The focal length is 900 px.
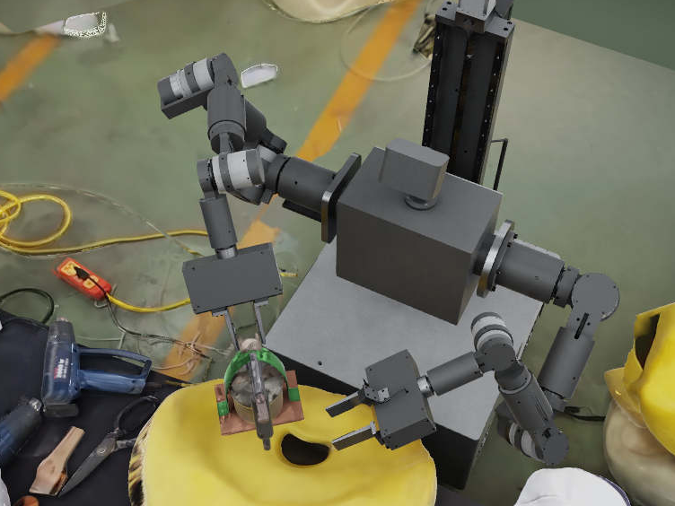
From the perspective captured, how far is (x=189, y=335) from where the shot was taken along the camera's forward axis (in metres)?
2.465

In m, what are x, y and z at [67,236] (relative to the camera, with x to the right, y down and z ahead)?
(-0.785, -0.048, 2.672)

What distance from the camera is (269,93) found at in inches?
120.41

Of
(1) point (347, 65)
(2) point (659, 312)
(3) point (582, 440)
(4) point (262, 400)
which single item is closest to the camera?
(4) point (262, 400)

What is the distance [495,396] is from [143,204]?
1.290m

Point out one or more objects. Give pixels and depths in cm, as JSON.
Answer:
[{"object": "dark scissors", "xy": [83, 473], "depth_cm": 184.7}, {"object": "red power strip", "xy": [80, 273], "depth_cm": 252.4}, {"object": "blue heat gun", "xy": [56, 389], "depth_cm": 190.3}]

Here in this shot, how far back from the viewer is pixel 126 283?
2.569m

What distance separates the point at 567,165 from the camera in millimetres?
2871

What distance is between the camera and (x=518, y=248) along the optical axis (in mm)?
1763

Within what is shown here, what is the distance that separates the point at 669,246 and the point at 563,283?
1102mm

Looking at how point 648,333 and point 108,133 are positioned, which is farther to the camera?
point 108,133

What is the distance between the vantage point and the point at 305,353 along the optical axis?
2066 millimetres

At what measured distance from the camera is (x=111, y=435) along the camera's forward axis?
1898 mm

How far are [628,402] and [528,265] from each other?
2.018ft

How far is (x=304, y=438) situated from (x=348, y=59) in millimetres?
1683

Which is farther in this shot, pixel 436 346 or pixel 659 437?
pixel 436 346

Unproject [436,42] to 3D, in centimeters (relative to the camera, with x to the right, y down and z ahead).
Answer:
(18.7, -39.7, 169.3)

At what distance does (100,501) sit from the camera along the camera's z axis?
1820 mm
